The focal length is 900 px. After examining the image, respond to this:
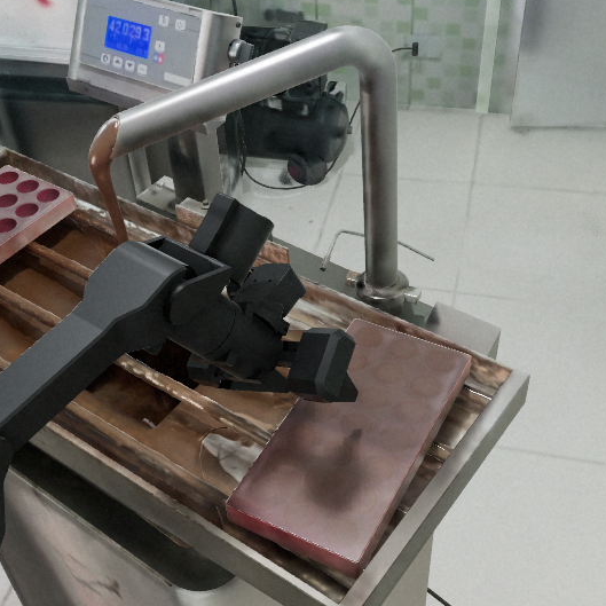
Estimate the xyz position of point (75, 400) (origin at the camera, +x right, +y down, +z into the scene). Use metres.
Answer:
(-0.256, 0.110, 1.004)

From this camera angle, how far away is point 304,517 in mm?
804

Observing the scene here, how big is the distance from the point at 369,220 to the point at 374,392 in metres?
0.228

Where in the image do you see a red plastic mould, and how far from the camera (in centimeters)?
(354, 464), 84.5 centimeters

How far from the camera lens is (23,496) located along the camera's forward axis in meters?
1.034

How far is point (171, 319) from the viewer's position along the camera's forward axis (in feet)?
2.259

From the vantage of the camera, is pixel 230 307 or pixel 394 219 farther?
pixel 394 219

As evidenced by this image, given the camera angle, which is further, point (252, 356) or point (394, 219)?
point (394, 219)

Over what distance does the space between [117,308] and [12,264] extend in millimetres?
566

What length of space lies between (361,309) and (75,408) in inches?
13.14

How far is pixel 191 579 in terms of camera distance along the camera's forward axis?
89.3 centimetres

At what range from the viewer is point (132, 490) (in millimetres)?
863

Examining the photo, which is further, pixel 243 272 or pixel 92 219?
pixel 92 219

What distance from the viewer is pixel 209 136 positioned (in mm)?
1253

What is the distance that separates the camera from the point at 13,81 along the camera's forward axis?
2209mm

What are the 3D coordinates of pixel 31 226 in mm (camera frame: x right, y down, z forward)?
(-350, -99, 1147)

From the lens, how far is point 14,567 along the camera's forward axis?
1.300m

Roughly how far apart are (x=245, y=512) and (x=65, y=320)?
0.258m
